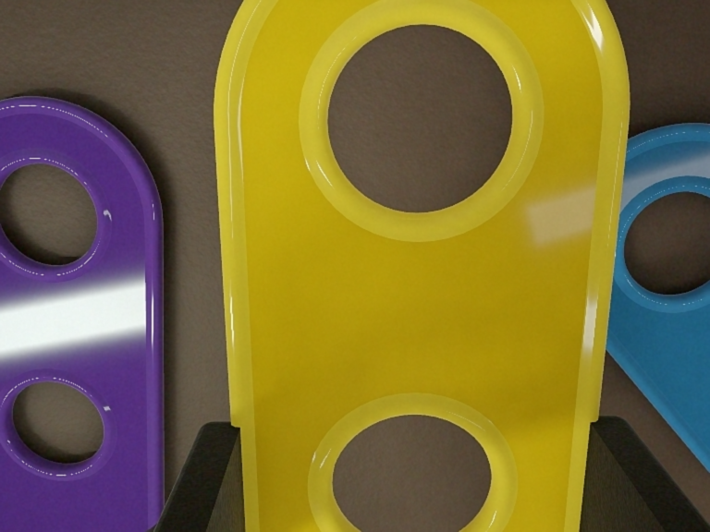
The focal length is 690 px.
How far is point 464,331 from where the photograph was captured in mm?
93

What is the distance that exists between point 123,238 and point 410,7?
95 mm

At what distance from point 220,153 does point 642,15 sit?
10.0 cm

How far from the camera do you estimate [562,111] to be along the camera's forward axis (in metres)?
0.085

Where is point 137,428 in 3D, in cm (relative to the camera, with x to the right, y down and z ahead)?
(-5.3, 3.9, 16.6)

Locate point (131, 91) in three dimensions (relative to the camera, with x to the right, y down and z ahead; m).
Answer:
(-0.048, -0.038, 0.149)

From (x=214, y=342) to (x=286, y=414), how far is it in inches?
2.82

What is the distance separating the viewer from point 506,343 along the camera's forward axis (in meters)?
0.094

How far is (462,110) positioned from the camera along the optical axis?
14.7cm

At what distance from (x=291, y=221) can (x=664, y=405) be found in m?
0.111

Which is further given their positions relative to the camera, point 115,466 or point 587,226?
point 115,466

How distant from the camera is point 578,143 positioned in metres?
0.086

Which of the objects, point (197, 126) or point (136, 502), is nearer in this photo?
point (197, 126)

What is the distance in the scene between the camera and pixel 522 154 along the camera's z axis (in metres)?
0.086

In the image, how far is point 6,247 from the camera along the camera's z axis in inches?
6.10

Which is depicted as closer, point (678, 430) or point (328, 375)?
point (328, 375)

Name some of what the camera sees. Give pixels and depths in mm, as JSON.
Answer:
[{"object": "yellow plate", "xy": [474, 295], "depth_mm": 92}]

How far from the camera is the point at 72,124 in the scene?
14.6cm
